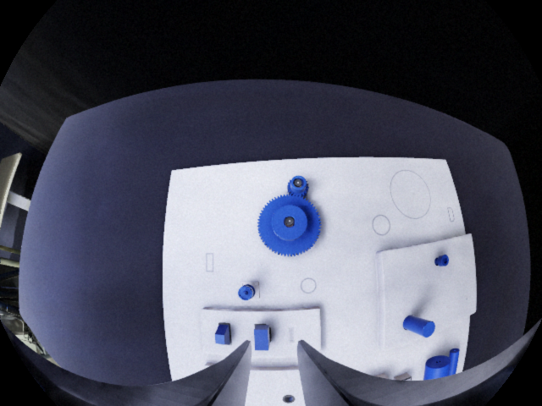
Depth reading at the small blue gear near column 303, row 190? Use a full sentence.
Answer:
The depth of the small blue gear near column 303, row 190 is 20 cm.
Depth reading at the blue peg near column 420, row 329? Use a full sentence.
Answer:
The depth of the blue peg near column 420, row 329 is 12 cm.
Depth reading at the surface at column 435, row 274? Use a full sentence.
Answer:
The depth of the surface at column 435, row 274 is 16 cm.
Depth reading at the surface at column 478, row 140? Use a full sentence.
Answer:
The depth of the surface at column 478, row 140 is 23 cm.
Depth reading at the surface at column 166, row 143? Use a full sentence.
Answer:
The depth of the surface at column 166, row 143 is 26 cm.
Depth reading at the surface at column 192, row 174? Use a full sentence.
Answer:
The depth of the surface at column 192, row 174 is 23 cm.
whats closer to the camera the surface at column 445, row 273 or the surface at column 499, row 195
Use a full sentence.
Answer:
Depth-wise, of the surface at column 445, row 273 and the surface at column 499, row 195, the nearer is the surface at column 445, row 273.
